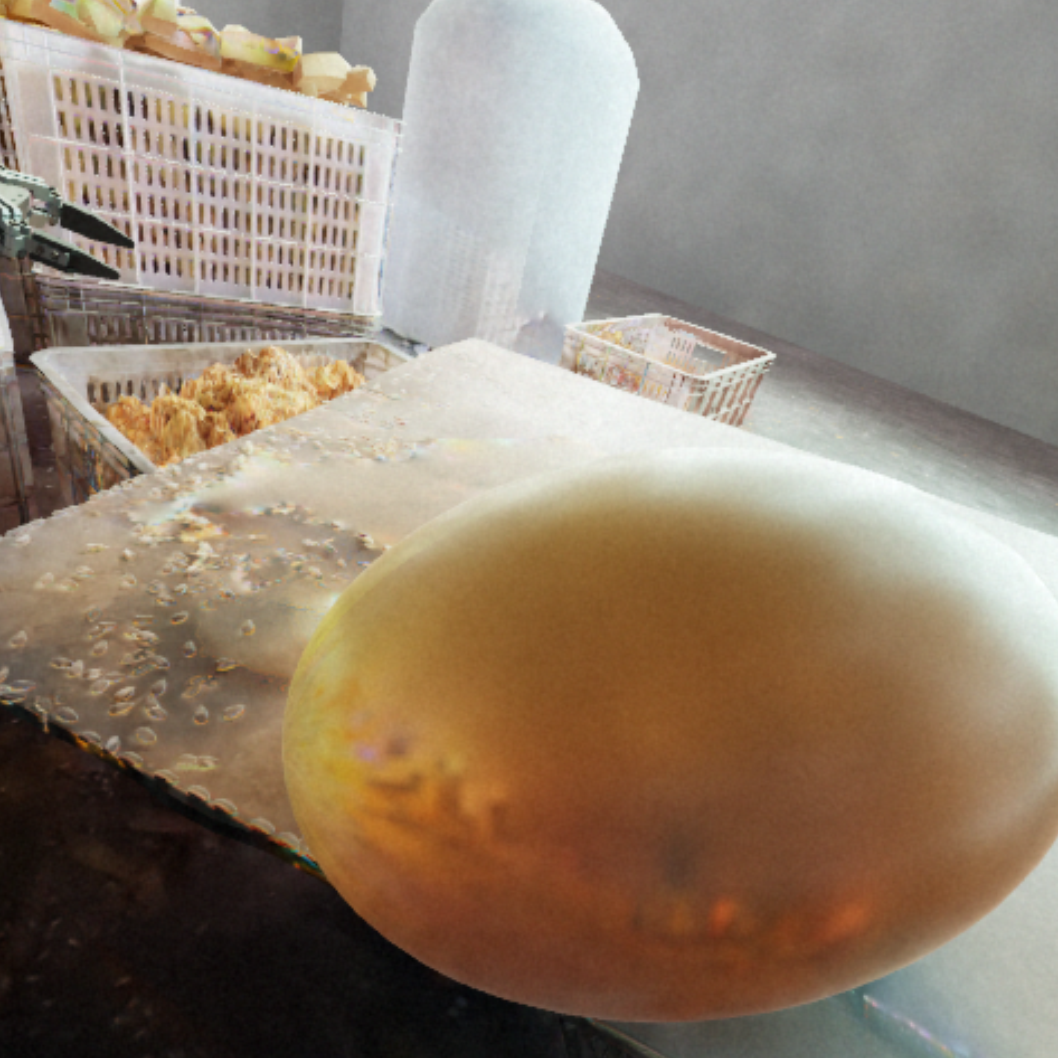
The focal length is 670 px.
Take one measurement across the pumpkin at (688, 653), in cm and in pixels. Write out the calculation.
True size ≈ 19.1 cm
Endpoints: (688, 447), (688, 1021)
Size in pixels = 1021 − 447 = 574 px
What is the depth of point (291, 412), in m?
0.810
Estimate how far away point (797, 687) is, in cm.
18.8
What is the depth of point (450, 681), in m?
0.193
